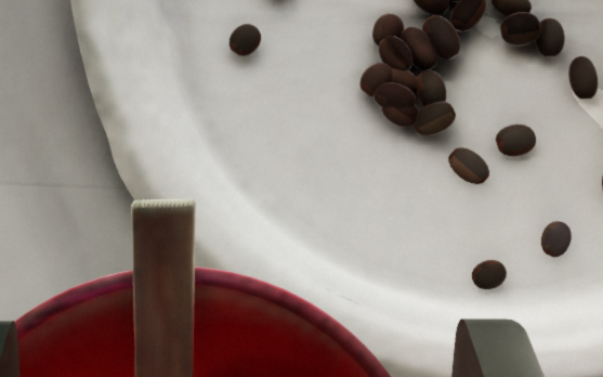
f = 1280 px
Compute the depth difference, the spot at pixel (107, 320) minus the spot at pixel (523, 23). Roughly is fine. -12 centimeters
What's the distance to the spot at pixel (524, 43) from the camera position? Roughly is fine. 36 centimeters
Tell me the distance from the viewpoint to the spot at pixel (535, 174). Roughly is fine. 35 centimeters
